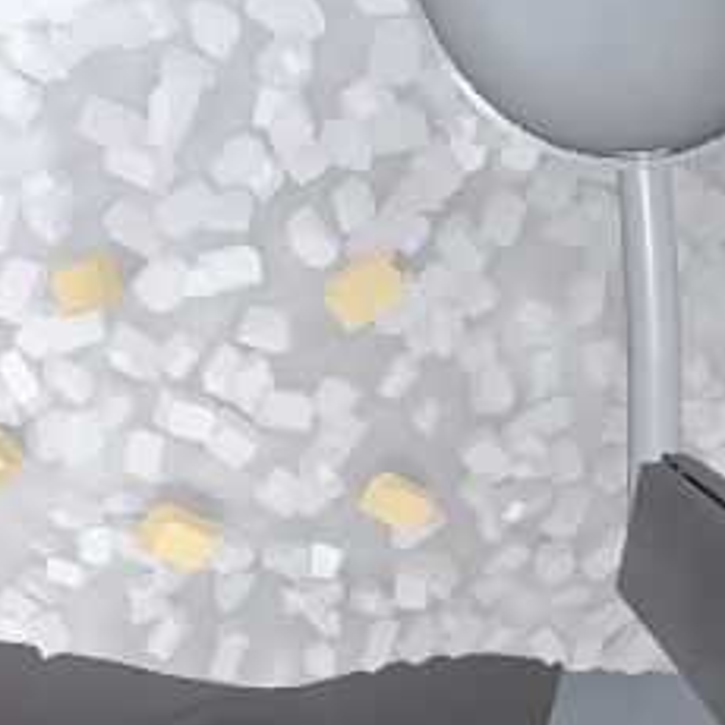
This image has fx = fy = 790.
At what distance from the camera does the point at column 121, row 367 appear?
174 mm

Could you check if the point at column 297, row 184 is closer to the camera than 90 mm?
No

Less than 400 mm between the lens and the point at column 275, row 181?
Yes

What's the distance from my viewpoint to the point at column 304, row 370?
187 mm

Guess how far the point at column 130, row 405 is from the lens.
176 mm

